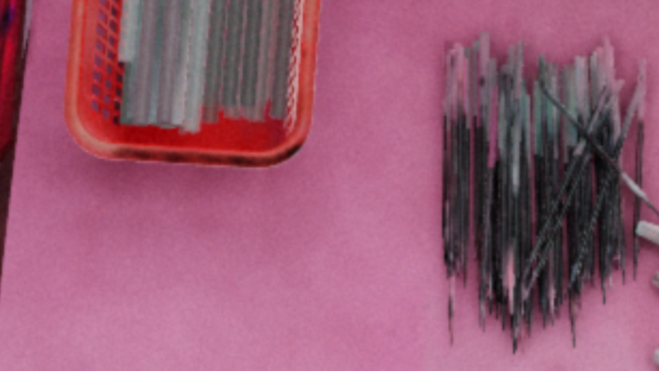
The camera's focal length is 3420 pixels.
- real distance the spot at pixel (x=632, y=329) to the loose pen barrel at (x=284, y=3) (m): 0.29
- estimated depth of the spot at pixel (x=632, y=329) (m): 2.02
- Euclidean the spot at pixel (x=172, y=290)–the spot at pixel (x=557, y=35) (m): 0.28
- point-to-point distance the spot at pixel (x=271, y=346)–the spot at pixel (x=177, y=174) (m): 0.12
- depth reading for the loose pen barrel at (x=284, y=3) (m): 2.05
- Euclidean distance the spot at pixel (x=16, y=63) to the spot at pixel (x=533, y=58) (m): 0.32
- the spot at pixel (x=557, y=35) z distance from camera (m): 2.06
